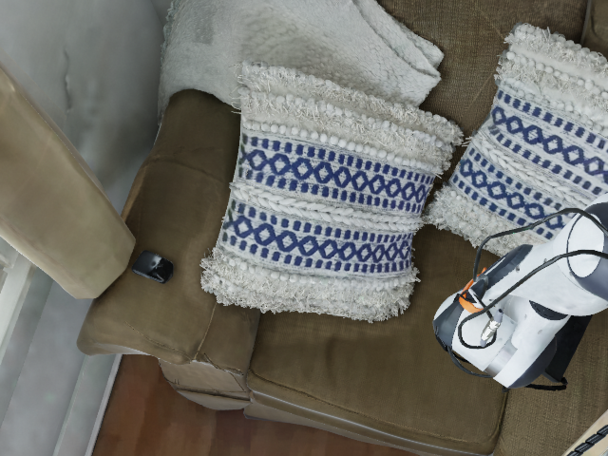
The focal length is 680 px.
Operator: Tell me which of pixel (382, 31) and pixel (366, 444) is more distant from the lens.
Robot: Pixel (366, 444)
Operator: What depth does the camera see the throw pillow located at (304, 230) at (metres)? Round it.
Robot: 1.3 m
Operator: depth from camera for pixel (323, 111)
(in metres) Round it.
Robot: 1.2 m
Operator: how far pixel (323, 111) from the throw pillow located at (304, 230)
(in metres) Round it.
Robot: 0.2 m
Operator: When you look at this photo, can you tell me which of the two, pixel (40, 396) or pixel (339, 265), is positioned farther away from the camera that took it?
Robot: Pixel (40, 396)
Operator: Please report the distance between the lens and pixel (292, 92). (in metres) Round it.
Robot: 1.2 m
